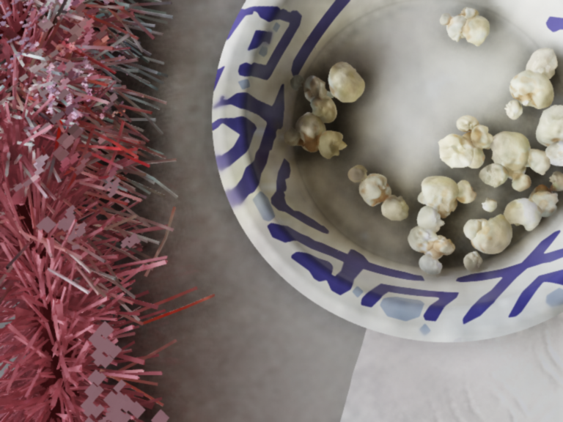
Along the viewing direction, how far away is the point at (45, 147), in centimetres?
33.4 cm

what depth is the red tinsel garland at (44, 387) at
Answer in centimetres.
32.7 cm

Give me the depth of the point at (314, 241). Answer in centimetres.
33.3 cm

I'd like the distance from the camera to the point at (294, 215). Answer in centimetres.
33.5 cm

